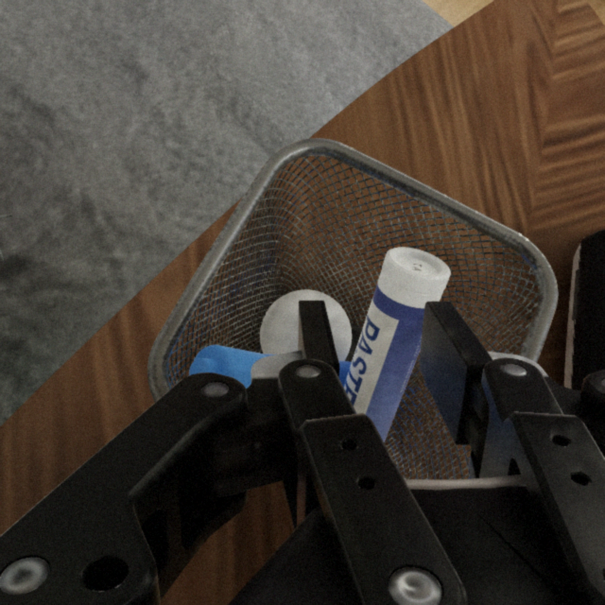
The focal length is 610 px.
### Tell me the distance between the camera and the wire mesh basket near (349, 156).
191 mm

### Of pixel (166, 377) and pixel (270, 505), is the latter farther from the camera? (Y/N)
Y

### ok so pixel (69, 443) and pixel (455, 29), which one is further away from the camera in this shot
Pixel (455, 29)

